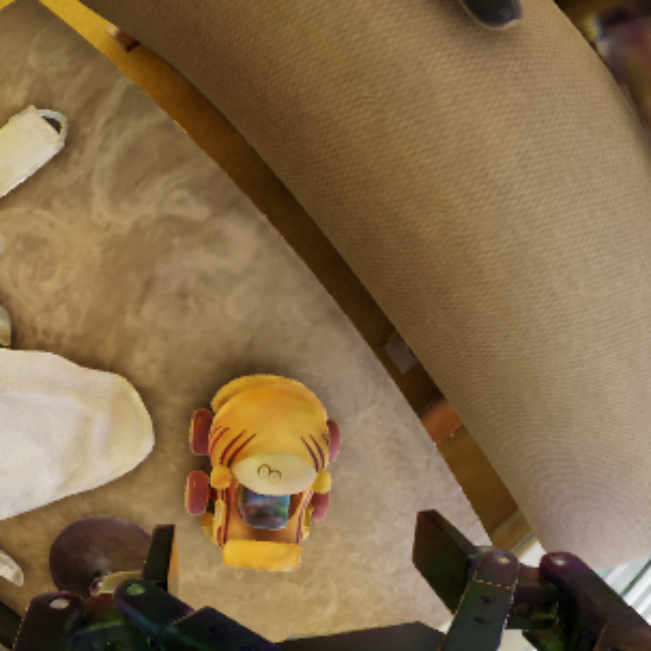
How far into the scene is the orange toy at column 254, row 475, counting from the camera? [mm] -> Roughly 252 millimeters.
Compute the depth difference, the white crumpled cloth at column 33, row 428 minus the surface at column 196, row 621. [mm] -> 167 millimeters more distance.
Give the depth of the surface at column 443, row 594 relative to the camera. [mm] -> It's 133 millimeters away.
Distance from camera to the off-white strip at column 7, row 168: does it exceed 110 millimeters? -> yes
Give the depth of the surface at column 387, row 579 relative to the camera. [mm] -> Around 358 millimeters.
